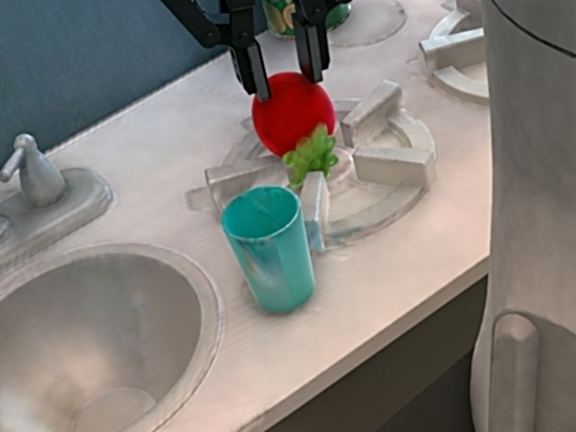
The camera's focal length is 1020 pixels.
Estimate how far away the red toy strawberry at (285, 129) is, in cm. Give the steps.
Real size ≈ 4.5 cm
Opposite edges: (257, 135), (335, 120)
Size in the image = √((335 - 257)² + (135 - 120)²) = 79 px
Depth = focal length · real size / size in the image = 1020 · 4.5 / 79 = 58.1 cm
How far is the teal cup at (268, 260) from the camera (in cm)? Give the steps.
Real size ≈ 6.5 cm
Opposite edges: (256, 187), (278, 311)
Size in the image = √((278 - 256)² + (311 - 187)²) = 126 px
Depth = focal length · real size / size in the image = 1020 · 6.5 / 126 = 52.6 cm
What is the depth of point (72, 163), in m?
0.672
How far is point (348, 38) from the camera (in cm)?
71.3
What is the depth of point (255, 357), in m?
0.508
